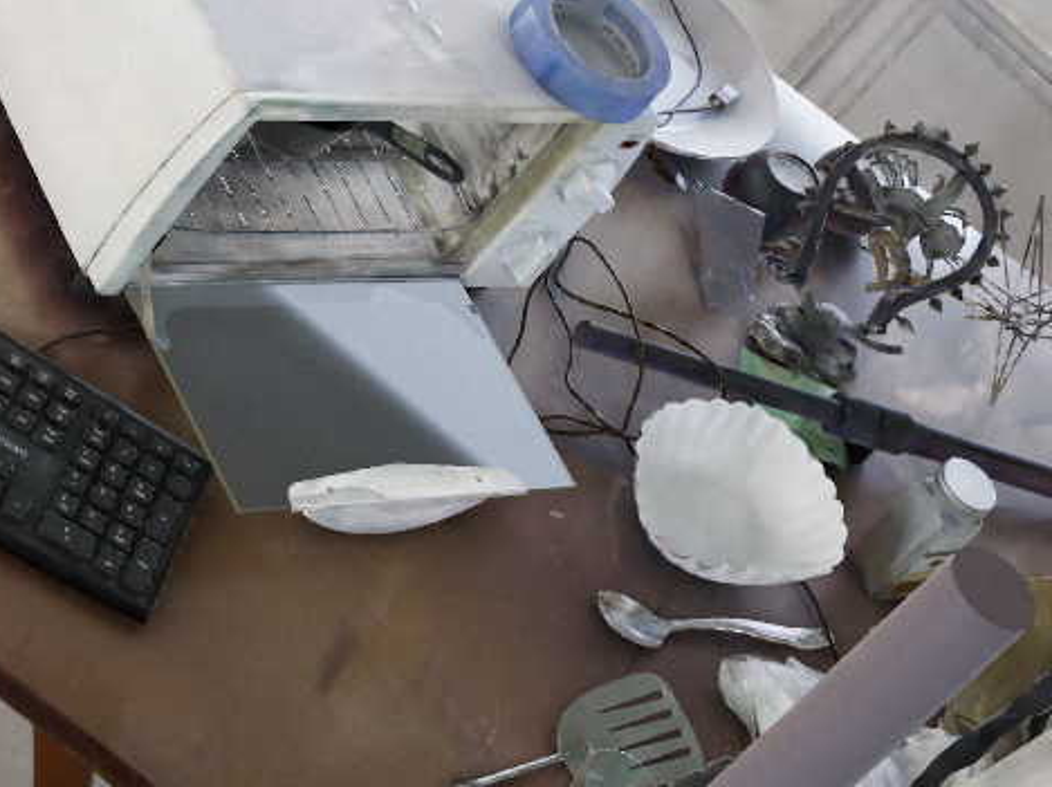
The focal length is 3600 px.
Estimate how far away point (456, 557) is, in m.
2.271
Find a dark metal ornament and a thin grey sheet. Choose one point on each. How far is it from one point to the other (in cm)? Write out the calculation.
Dark metal ornament: at (914, 216), depth ≈ 249.1 cm
Thin grey sheet: at (730, 265), depth ≈ 258.5 cm
Gap across the image ≈ 12.2 cm
Depth gap = 258.5 − 249.1 = 9.4 cm
Distance = √(gap across the image² + depth gap²) = √(12.2² + 9.4²) = 15.4 cm
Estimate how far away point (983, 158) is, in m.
3.922
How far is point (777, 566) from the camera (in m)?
2.394
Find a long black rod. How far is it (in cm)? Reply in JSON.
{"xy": [909, 438], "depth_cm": 252.9}
